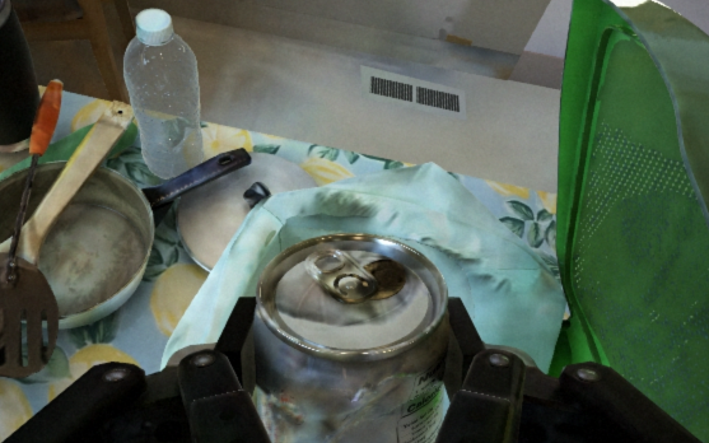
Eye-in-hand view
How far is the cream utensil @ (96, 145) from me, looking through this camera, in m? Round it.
0.53 m

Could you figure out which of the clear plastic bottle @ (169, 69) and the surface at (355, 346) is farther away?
the clear plastic bottle @ (169, 69)

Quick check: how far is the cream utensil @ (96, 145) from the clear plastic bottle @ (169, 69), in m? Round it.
0.12 m

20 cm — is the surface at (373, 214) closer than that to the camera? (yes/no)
no

